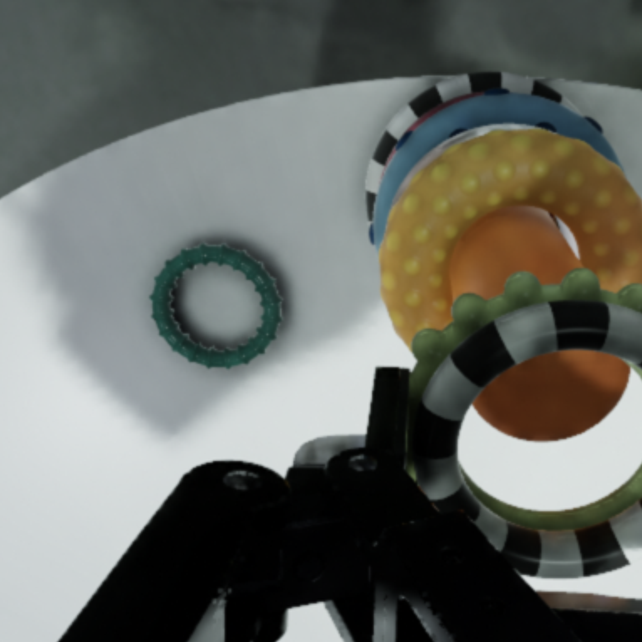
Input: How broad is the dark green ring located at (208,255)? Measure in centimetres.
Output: 6.0
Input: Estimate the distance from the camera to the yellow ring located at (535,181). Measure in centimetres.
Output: 23.2
